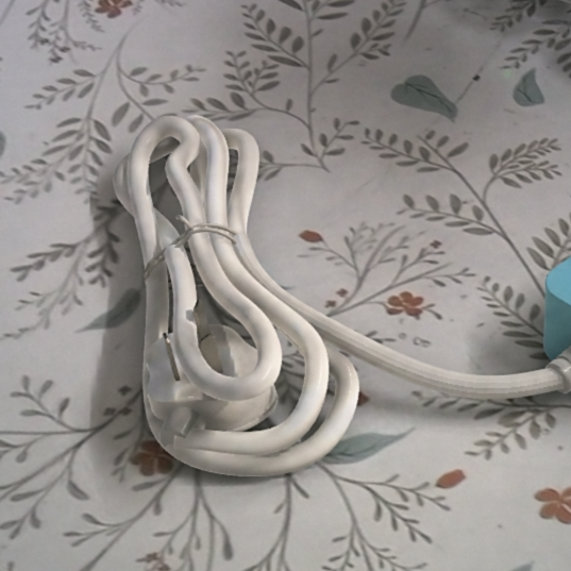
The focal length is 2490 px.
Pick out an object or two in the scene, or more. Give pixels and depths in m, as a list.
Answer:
- white power strip cord [548,383]: 0.800 m
- bundled white cable [196,401]: 0.799 m

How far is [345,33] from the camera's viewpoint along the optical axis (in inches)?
38.51

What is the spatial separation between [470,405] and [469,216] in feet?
0.32

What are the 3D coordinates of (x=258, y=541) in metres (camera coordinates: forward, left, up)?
(0.777, 0.008, -0.080)

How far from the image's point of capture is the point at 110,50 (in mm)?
983

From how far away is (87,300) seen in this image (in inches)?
34.29

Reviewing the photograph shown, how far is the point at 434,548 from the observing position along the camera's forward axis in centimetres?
76.9

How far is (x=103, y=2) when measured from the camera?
1.01 meters

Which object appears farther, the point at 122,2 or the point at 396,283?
the point at 122,2

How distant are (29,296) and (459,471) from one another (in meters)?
0.18

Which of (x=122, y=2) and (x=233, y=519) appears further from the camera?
(x=122, y=2)

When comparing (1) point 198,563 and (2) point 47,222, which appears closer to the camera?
(1) point 198,563

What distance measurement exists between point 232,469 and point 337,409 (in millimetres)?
39

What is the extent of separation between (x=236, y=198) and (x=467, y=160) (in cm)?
9.4

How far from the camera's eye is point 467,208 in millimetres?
891

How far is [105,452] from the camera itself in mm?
813

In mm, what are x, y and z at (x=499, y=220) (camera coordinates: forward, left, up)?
(884, -76, 23)

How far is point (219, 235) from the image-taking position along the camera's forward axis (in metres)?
0.85
